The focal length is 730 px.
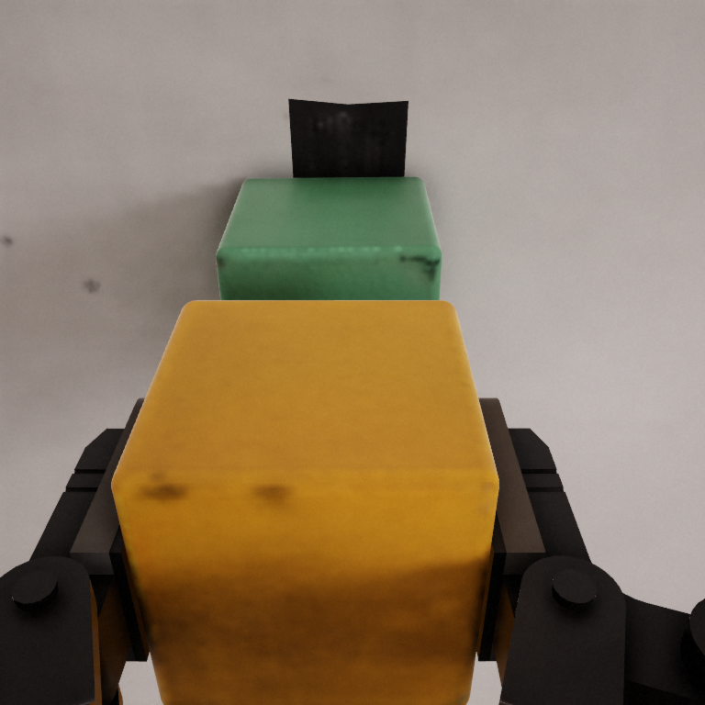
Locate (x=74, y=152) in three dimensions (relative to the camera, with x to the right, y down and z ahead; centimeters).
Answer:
(-7.1, -5.1, 18.7)

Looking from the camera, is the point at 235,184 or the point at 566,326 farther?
the point at 566,326

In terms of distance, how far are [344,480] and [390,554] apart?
0.01 m

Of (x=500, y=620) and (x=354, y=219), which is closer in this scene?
(x=500, y=620)

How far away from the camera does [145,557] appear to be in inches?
3.63

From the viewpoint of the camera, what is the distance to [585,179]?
0.19 metres

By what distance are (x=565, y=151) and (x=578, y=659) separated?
0.460 feet

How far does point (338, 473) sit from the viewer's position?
87 mm

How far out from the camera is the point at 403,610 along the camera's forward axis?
0.10m

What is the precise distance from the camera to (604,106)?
0.593 feet

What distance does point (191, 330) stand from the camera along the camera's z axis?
4.56 inches

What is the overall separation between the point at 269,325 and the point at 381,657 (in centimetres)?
5.2

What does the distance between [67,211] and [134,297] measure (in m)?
0.03

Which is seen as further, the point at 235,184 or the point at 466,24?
the point at 235,184

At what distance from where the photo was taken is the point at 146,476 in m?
0.09

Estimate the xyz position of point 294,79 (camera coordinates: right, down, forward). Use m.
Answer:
(-0.014, -0.066, 0.177)

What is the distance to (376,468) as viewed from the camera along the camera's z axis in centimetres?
8.8
